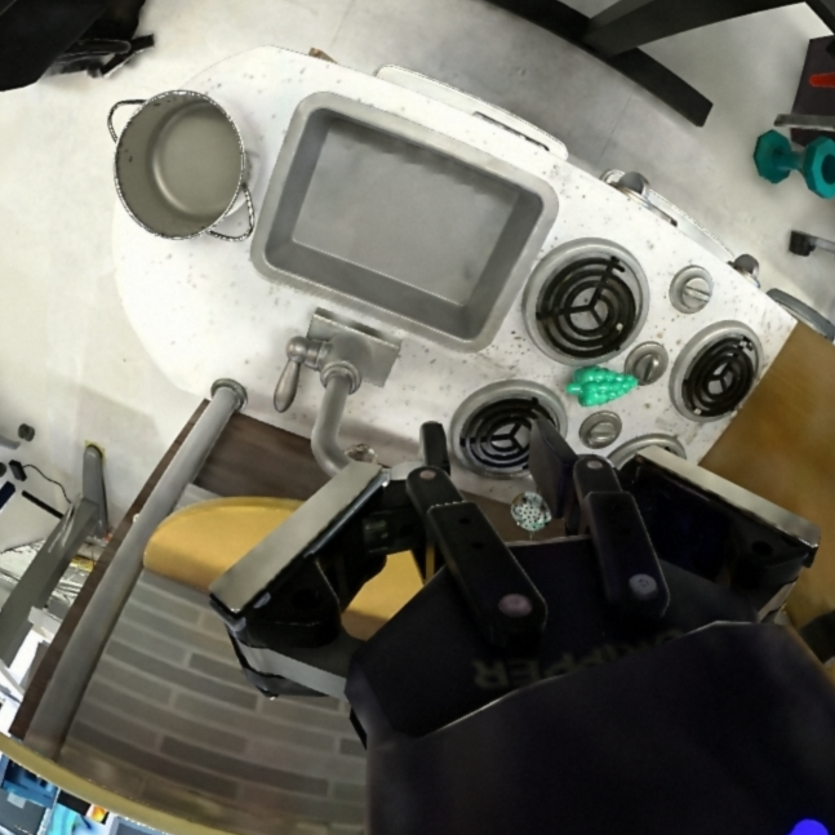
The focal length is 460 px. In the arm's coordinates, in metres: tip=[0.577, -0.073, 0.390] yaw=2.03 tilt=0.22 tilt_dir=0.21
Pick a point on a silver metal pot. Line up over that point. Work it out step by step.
Silver metal pot: pixel (169, 150)
Where the gripper would land: (447, 238)
Offset right in the image ≈ -0.265 m
Offset up in the image ≈ 0.118 m
Image right, in the arm's axes = (cos(yaw), sin(yaw)) = (cos(2.03), sin(2.03)) = (-0.443, 0.896)
Image up, in the arm's axes = (-sin(yaw), cos(yaw)) = (-0.896, -0.443)
Move = offset right * image right + offset up * image up = -0.265 * (-0.443, 0.896) + 0.118 * (-0.896, -0.443) = (0.012, -0.290) m
New position = tip + move = (0.577, -0.073) + (0.012, -0.290) = (0.589, -0.363) m
Length of the move = sqrt(0.012^2 + (-0.290)^2) = 0.290 m
Already lined up (within 0.02 m)? 0.290 >= 0.02, so no
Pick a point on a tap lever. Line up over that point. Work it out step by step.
Tap lever: pixel (302, 349)
Where the gripper would land: (447, 238)
Offset right in the image ≈ -0.134 m
Offset up in the image ≈ -0.072 m
Image right, in the arm's axes = (cos(yaw), sin(yaw)) = (cos(2.03), sin(2.03)) = (-0.443, 0.896)
Image up, in the arm's axes = (-sin(yaw), cos(yaw)) = (-0.896, -0.443)
Move = offset right * image right + offset up * image up = -0.134 * (-0.443, 0.896) + (-0.072) * (-0.896, -0.443) = (0.124, -0.088) m
New position = tip + move = (0.577, -0.073) + (0.124, -0.088) = (0.701, -0.161) m
Length of the move = sqrt(0.124^2 + (-0.088)^2) = 0.152 m
Already lined up (within 0.02 m)? 0.152 >= 0.02, so no
